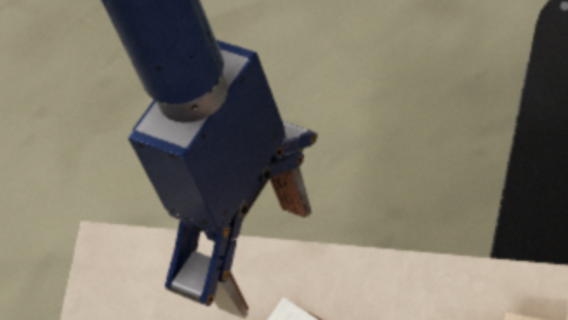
How far is the spot at <231, 110> away from the spot at <282, 301>? Use centimeters. Leave out the unit.
Answer: 27.7
What is the distance between the camera and the spot at <271, 133>? Use centimeters. Leave out the unit.
Answer: 82.8
What's the depth of the spot at <231, 110> in this frame? Use centimeters. Leave out the unit.
Answer: 77.9
